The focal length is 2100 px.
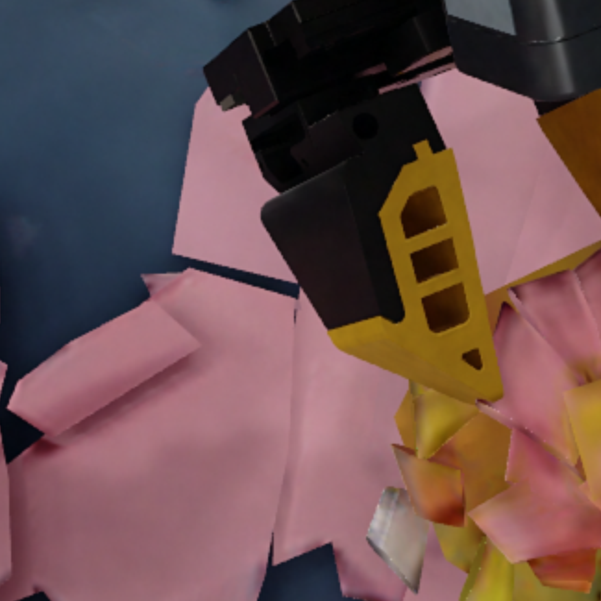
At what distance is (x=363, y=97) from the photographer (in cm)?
47.1

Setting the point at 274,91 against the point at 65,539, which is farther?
the point at 65,539

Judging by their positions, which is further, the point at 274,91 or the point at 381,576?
the point at 381,576

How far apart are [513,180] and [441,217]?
0.468 feet

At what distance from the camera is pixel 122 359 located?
555 mm

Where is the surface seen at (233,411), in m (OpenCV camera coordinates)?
(-0.018, 0.029, 0.553)

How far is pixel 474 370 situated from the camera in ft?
1.545

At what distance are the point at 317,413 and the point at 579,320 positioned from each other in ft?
0.316

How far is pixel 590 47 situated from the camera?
39.6cm

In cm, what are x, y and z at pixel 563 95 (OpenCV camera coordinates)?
(5.0, -3.9, 39.8)

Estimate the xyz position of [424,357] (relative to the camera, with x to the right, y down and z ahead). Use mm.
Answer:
(27, 13, 465)

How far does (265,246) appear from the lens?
583mm

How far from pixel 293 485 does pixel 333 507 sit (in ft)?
0.039

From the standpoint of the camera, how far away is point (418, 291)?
46.0cm

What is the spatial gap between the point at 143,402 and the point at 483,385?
0.115 m

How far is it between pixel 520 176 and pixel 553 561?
6.15 inches

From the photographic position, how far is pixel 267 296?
1.880ft

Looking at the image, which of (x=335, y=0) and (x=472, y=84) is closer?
(x=335, y=0)

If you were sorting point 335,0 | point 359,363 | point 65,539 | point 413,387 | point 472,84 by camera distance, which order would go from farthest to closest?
1. point 472,84
2. point 359,363
3. point 65,539
4. point 413,387
5. point 335,0

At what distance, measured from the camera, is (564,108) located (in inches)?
20.09

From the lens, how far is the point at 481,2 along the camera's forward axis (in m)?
0.405

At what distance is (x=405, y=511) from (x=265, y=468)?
0.203 feet

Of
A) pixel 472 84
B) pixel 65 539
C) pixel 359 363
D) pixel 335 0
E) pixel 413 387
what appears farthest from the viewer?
pixel 472 84
